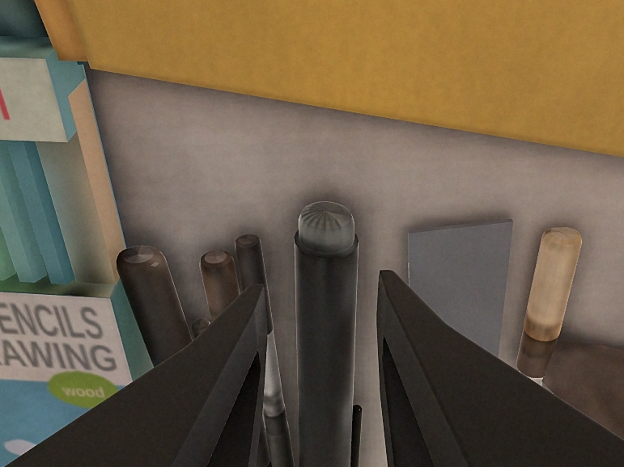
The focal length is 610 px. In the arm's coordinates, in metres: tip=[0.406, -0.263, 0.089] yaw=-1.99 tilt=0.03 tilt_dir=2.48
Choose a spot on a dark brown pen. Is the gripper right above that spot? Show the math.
Dark brown pen: at (137, 267)
Spot straight below the gripper: (322, 275)
Offset right in the picture ≈ -0.044 m
Offset up in the picture ≈ -0.002 m
Picture right, in the arm's axes = (cos(yaw), sin(yaw)) = (cos(-1.99), sin(-1.99)) = (-0.407, -0.913)
Picture up, in the arm's axes = (-sin(yaw), cos(yaw)) = (0.913, -0.407)
Move = offset right × picture right + offset up × picture up = -0.044 × (-0.407, -0.913) + (-0.002) × (0.913, -0.407) = (0.016, 0.041) m
Target = tip + move = (0.406, -0.263) + (0.016, 0.041) = (0.422, -0.222) m
Distance to move = √(0.016² + 0.041²) = 0.044 m
Lined up (within 0.02 m)? 0.044 ≥ 0.02, so no
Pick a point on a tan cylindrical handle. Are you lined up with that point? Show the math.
Tan cylindrical handle: at (545, 315)
Spot straight below the gripper: (322, 275)
Offset right in the picture ≈ 0.057 m
Offset up in the picture ≈ -0.020 m
Picture right, in the arm's axes = (cos(yaw), sin(yaw)) = (cos(-1.99), sin(-1.99)) = (-0.407, -0.913)
Picture up, in the arm's axes = (-sin(yaw), cos(yaw)) = (0.913, -0.407)
Move = offset right × picture right + offset up × picture up = 0.057 × (-0.407, -0.913) + (-0.020) × (0.913, -0.407) = (-0.041, -0.044) m
Target = tip + move = (0.406, -0.263) + (-0.041, -0.044) = (0.365, -0.307) m
Distance to move = √((-0.041)² + (-0.044)²) = 0.060 m
Lined up (within 0.02 m)? 0.060 ≥ 0.02, so no
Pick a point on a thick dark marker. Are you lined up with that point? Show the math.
Thick dark marker: at (324, 326)
Spot straight below the gripper: (322, 275)
Offset right in the picture ≈ 0.000 m
Offset up in the picture ≈ -0.017 m
Picture right, in the arm's axes = (cos(yaw), sin(yaw)) = (cos(-1.99), sin(-1.99)) = (-0.407, -0.913)
Picture up, in the arm's axes = (-sin(yaw), cos(yaw)) = (0.913, -0.407)
Move = offset right × picture right + offset up × picture up = 0.000 × (-0.407, -0.913) + (-0.017) × (0.913, -0.407) = (-0.016, 0.007) m
Target = tip + move = (0.406, -0.263) + (-0.016, 0.007) = (0.390, -0.256) m
Distance to move = √((-0.016)² + 0.007²) = 0.017 m
Lined up (within 0.02 m)? 0.017 < 0.02, so yes
